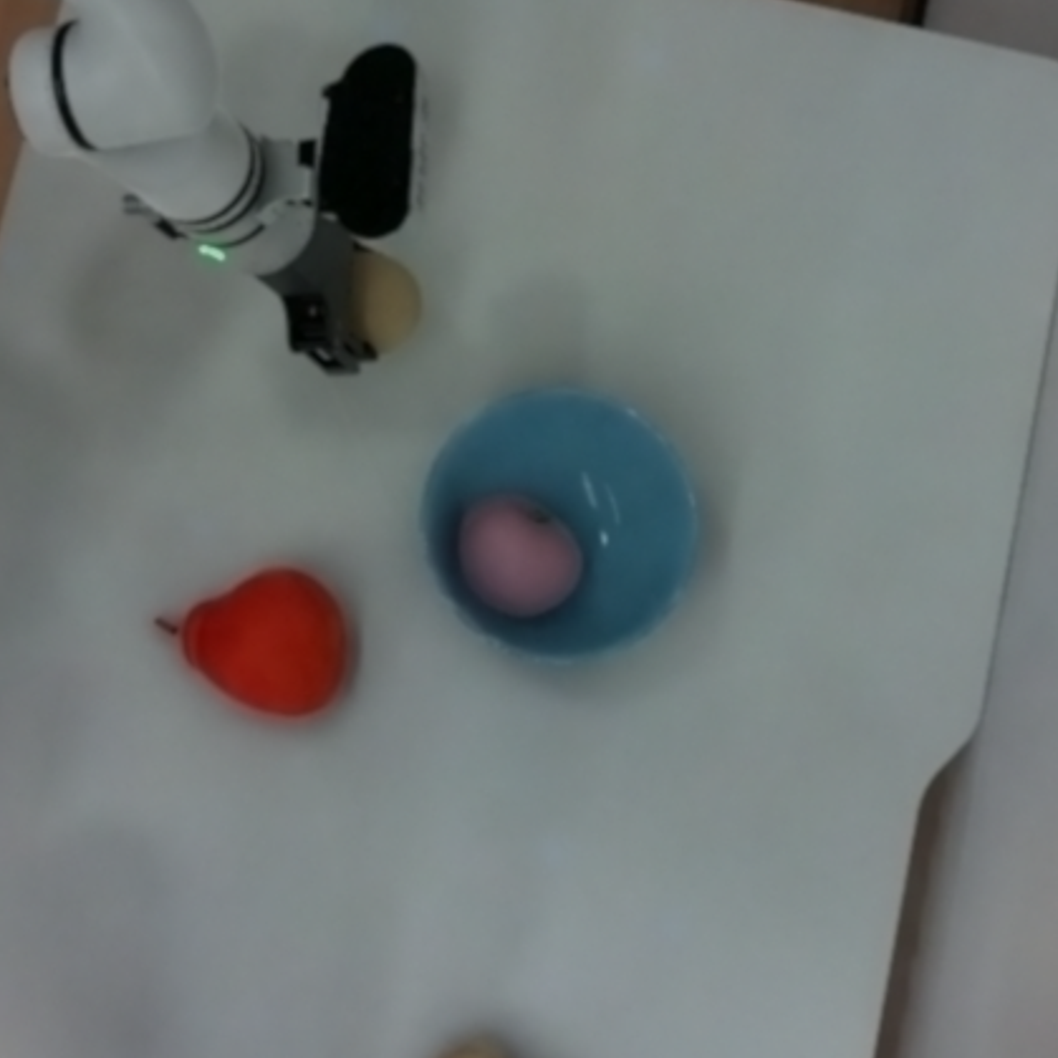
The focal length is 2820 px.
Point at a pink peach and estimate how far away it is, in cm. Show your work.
Position in the image: (534, 556)
Opposite edges: (469, 508), (561, 600)
Apparent size = √((561 − 469)² + (600 − 508)²) = 130 px
Physical size ≈ 7.1 cm
Distance from the camera = focal length × physical size / apparent size = 2820 × 7.1 / 130 = 154.0 cm
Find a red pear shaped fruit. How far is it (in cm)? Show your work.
Position in the image: (301, 670)
Opposite edges: (224, 593), (333, 701)
Apparent size = √((333 − 224)² + (701 − 593)²) = 153 px
Physical size ≈ 8.3 cm
Distance from the camera = focal length × physical size / apparent size = 2820 × 8.3 / 153 = 153.0 cm
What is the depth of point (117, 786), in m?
1.547
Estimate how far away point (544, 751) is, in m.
1.556
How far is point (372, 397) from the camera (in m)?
1.604
